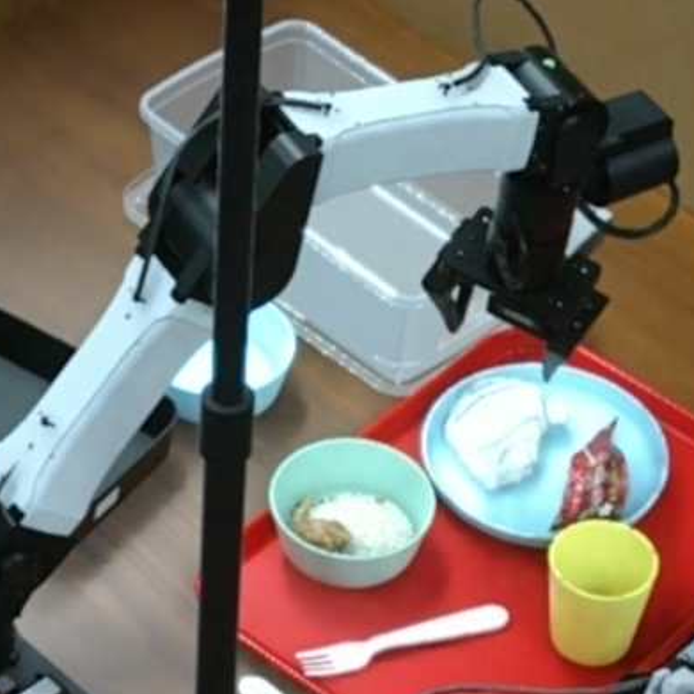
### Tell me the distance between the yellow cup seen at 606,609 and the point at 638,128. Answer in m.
about 0.33 meters

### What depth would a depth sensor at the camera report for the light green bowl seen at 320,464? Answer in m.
about 2.42 meters

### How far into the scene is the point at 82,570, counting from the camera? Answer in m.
about 2.38 meters

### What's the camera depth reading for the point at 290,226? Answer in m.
about 2.10 meters

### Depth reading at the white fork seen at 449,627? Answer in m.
about 2.34 meters

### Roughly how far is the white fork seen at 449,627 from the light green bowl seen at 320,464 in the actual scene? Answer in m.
about 0.17 meters

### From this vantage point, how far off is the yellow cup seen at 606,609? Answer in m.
about 2.28 meters

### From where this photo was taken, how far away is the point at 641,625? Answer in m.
about 2.37 meters

